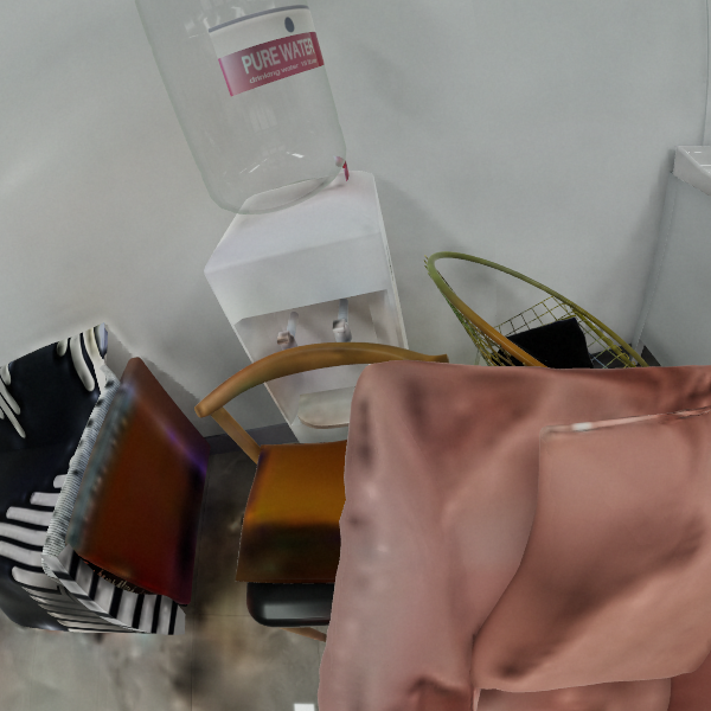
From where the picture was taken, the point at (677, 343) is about 89.6 centimetres away.
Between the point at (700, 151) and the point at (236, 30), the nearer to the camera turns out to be the point at (236, 30).
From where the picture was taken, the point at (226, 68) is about 39.1 centimetres away.
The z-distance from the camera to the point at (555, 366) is 74.2 centimetres.
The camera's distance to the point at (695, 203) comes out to 67.3 centimetres.
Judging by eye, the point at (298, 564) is 55.2 centimetres from the camera.
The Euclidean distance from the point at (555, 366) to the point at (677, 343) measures 57.3 centimetres.
